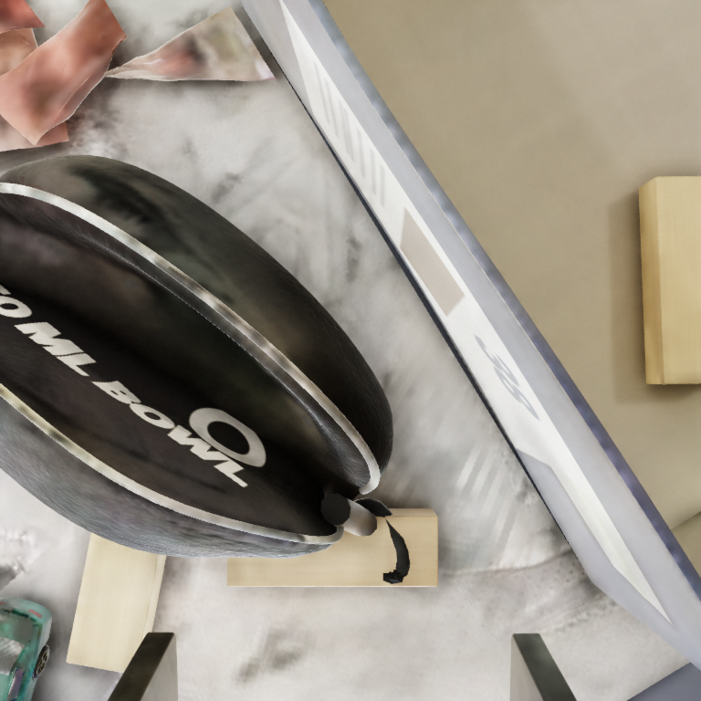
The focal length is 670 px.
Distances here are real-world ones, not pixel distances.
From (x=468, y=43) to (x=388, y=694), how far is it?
0.254m

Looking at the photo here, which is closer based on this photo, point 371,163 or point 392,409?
point 371,163

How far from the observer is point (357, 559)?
0.793ft

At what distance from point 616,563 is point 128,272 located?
178 mm

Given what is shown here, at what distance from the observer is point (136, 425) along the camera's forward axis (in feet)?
0.653

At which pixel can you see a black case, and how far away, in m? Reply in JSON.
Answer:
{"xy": [133, 431], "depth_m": 0.194}

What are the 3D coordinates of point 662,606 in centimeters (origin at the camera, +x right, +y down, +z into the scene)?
(8.4, 6.9, 18.0)

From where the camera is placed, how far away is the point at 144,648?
162mm

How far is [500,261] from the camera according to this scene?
0.849 feet

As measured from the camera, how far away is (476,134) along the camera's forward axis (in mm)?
261

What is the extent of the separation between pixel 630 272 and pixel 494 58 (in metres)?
0.099

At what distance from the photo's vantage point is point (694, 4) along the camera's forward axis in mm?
264

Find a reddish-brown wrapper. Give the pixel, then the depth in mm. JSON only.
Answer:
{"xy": [69, 61], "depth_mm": 244}

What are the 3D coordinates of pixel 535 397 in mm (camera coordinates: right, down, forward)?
(50, 13, 182)

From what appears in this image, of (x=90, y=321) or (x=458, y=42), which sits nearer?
(x=90, y=321)

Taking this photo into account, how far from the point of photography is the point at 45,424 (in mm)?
170

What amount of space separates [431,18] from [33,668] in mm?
287

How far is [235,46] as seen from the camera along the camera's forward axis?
0.252m
